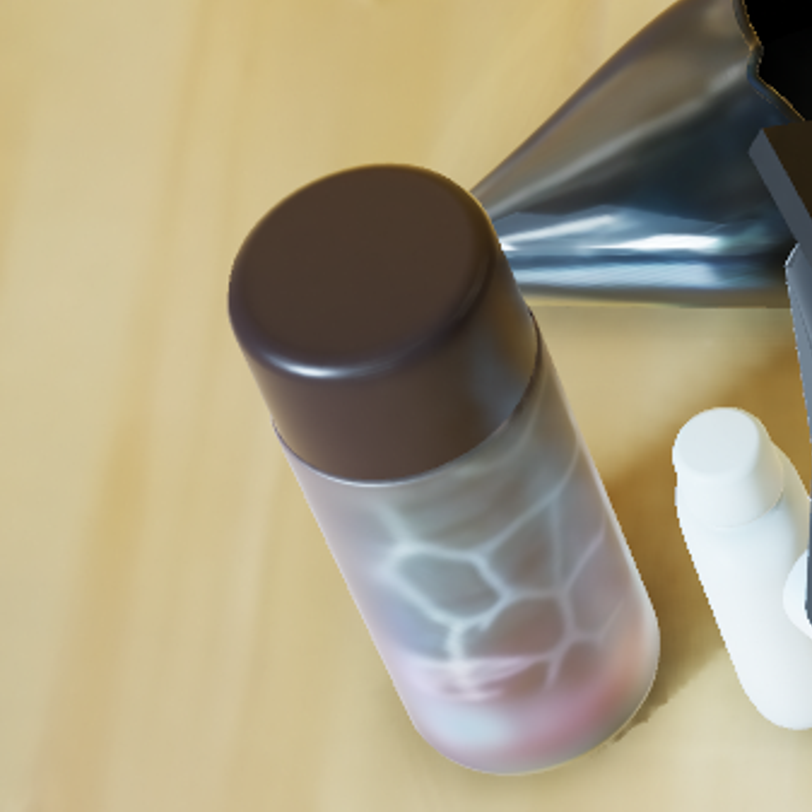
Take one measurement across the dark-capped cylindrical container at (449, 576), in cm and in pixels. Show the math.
True span ≈ 4.9 cm
Edge pixels: (361, 616), (611, 505)
Span in pixels = √((611 - 361)² + (616 - 505)²) = 274 px
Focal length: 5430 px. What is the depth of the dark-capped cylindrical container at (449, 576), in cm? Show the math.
Depth = focal length × true span / span in pixels = 5430 × 4.9 / 274 = 97.1 cm
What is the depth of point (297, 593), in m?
1.040
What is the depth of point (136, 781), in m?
1.019
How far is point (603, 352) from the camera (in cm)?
106.4
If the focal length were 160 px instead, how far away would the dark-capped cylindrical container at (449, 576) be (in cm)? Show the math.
Depth = focal length × true span / span in pixels = 160 × 4.9 / 274 = 2.9 cm
